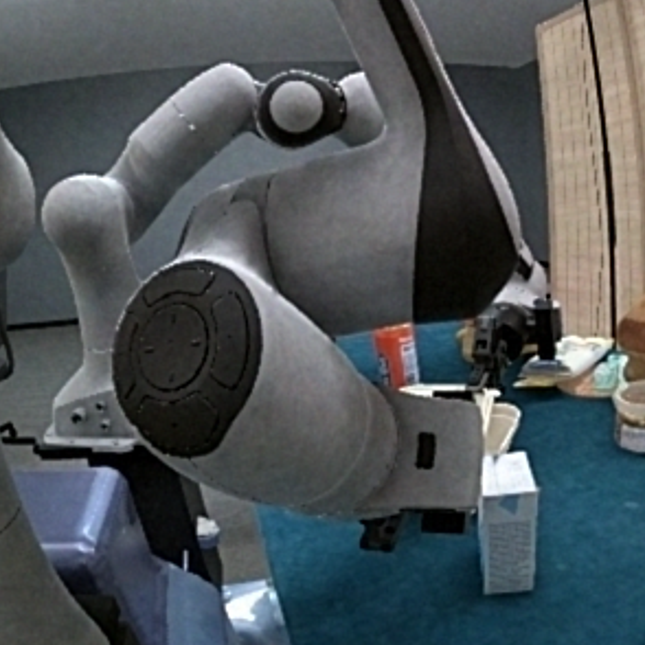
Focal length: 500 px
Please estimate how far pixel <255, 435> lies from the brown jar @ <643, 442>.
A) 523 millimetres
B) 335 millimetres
A
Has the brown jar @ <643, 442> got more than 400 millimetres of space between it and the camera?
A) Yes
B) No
A
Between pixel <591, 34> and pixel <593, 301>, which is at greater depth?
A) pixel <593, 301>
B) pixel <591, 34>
A
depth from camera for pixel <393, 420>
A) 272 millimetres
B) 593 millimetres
A
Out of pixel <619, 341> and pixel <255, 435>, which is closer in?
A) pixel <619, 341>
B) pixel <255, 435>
B
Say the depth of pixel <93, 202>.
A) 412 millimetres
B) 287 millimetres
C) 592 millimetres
C
